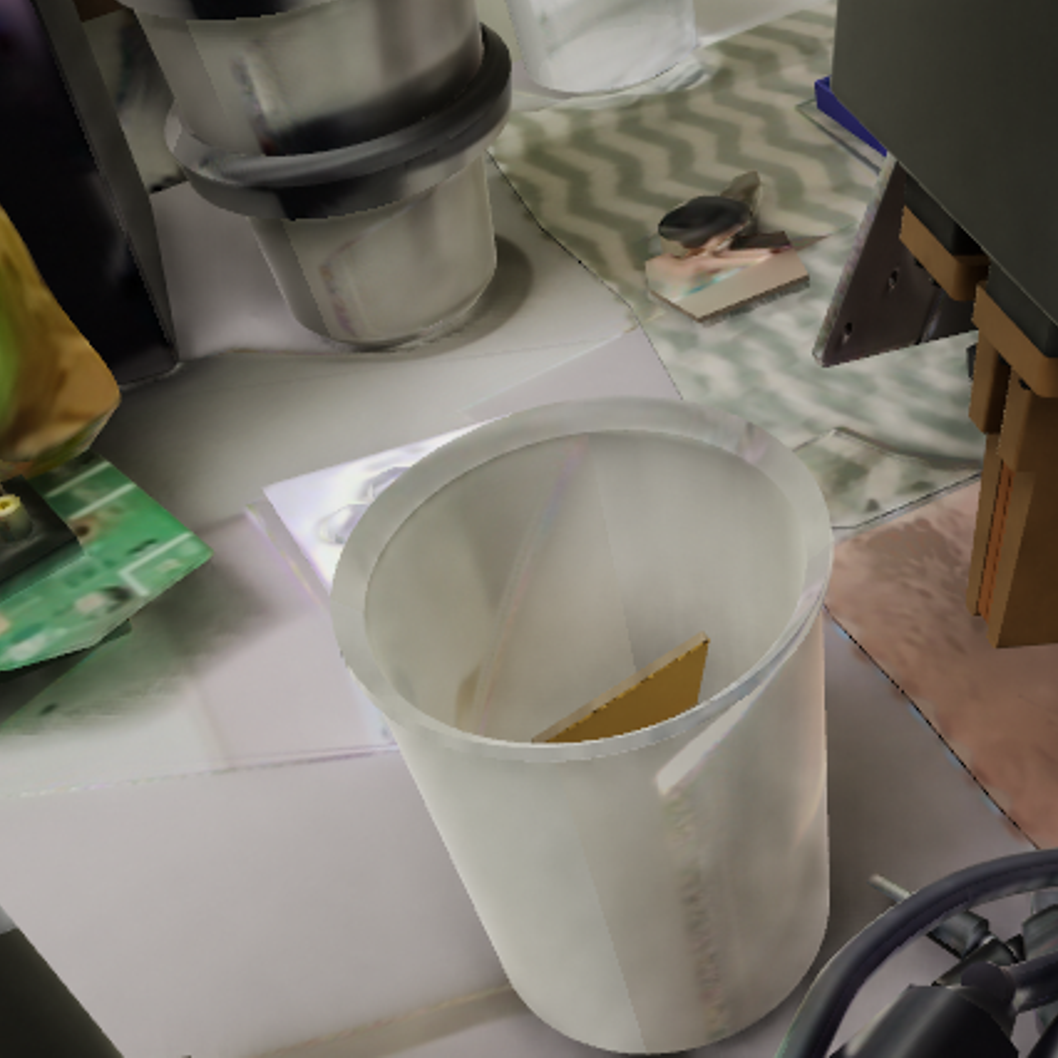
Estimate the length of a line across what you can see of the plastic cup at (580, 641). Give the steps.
Actual size ≈ 11.6 cm
Endpoints: (575, 1040), (584, 397)
Size in the image = √((584 - 575)² + (1040 - 397)²) = 643 px
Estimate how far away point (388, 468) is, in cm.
46.8
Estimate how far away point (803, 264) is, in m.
0.517
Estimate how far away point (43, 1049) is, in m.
0.146
